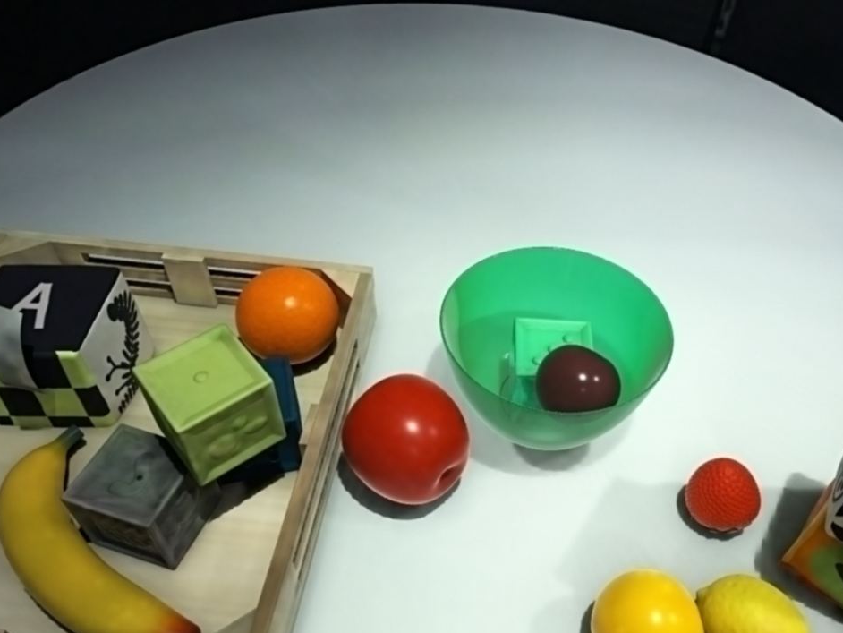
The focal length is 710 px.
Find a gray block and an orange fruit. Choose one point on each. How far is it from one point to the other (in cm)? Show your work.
Gray block: pixel (157, 491), depth ≈ 39.1 cm
Orange fruit: pixel (294, 315), depth ≈ 47.6 cm
Gap in the image plane ≈ 11.5 cm
Depth gap = 47.6 - 39.1 = 8.5 cm
Distance = √(gap in the image plane² + depth gap²) = √(11.5² + 8.5²) = 14.3 cm
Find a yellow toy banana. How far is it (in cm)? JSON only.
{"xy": [107, 599], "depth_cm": 36.6}
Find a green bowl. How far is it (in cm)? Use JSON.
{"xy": [486, 299], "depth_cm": 51.5}
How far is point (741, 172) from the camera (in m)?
0.75
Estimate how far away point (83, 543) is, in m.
0.39
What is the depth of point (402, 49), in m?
0.88
